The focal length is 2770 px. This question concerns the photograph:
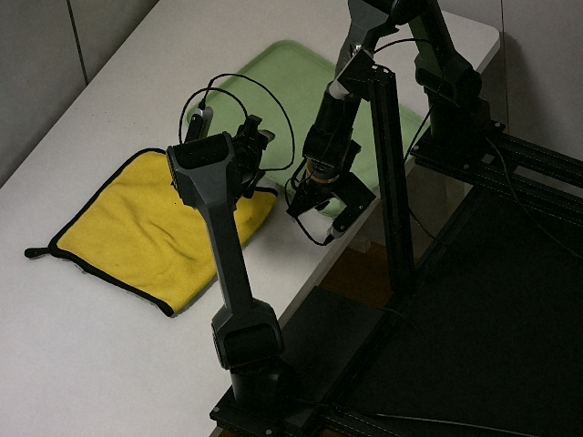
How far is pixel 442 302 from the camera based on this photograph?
4320 mm

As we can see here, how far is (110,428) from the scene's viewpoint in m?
4.242

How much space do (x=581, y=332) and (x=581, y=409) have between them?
0.150 m

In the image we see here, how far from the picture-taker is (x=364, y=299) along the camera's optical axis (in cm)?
536.0

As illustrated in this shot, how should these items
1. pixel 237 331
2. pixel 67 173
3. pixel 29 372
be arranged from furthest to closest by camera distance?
1. pixel 67 173
2. pixel 29 372
3. pixel 237 331

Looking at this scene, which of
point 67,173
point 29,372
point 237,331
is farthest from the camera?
point 67,173

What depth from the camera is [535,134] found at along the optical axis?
4.954m

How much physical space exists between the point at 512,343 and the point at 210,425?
0.480 meters

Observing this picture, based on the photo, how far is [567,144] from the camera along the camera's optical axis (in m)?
4.950

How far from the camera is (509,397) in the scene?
4.180m

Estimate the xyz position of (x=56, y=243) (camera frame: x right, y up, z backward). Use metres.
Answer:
(-0.382, -0.041, -4.500)

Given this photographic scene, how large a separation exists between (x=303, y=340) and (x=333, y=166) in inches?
10.65

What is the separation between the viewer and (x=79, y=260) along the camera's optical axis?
4.457m

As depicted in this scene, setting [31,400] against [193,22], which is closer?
[31,400]

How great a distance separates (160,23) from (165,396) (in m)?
0.841

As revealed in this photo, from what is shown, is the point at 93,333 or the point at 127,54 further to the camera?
the point at 127,54

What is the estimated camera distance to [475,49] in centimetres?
472.2

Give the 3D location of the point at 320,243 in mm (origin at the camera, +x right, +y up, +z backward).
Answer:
(45, -39, -4313)

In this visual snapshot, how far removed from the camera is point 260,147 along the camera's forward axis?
14.371ft

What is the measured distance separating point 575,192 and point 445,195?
0.276m

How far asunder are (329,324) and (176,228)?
1.228ft

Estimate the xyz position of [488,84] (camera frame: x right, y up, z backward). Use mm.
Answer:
(350, 238, -4906)
